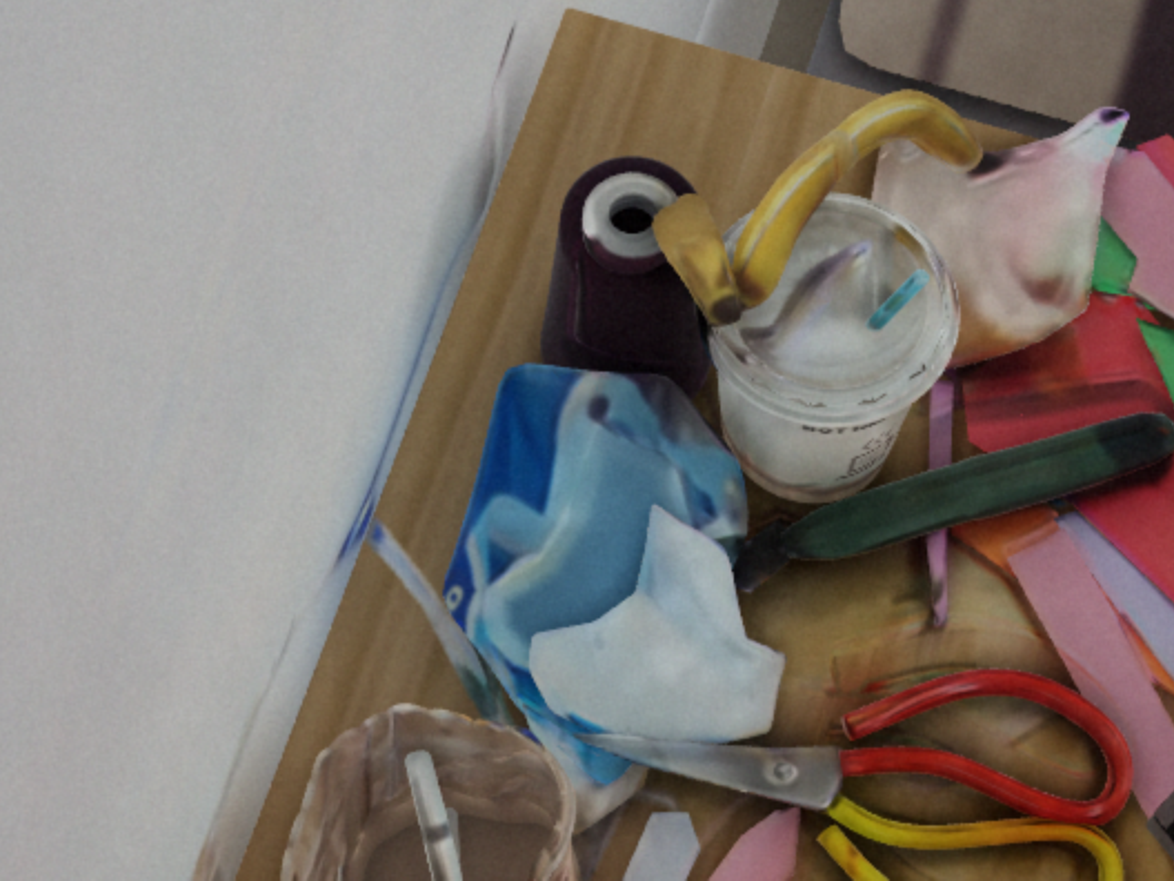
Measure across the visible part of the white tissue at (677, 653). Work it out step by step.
Physical span: about 7.1 cm
Edge pixels: (604, 734), (735, 590)
Apparent span = sqrt((735 - 604)^2 + (734 - 590)^2) = 195 px
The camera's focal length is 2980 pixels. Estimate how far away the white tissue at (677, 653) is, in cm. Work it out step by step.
Distance = focal length * physical span / apparent span = 2980 * 7.1 / 195 = 108.5 cm
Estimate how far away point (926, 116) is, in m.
1.051
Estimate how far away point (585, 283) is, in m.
1.039
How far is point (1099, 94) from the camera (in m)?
1.471
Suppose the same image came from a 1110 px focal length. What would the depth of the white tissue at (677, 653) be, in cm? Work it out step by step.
Distance = focal length * physical span / apparent span = 1110 * 7.1 / 195 = 40.4 cm
